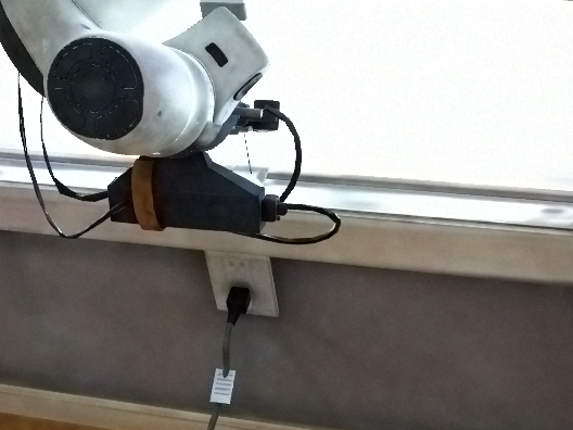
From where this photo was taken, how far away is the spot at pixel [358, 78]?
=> Maybe 103.8 cm.
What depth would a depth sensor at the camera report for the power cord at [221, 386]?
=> 121.3 cm.
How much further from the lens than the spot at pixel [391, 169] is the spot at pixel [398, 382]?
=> Roughly 21.4 cm.
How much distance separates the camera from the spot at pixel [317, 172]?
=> The camera is 114.7 cm from the spot at pixel [317, 172].
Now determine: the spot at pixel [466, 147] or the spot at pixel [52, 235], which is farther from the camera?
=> The spot at pixel [52, 235].
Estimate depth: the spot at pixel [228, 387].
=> It's about 121.1 cm away.
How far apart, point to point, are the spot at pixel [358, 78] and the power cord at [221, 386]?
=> They're about 40.2 cm apart.
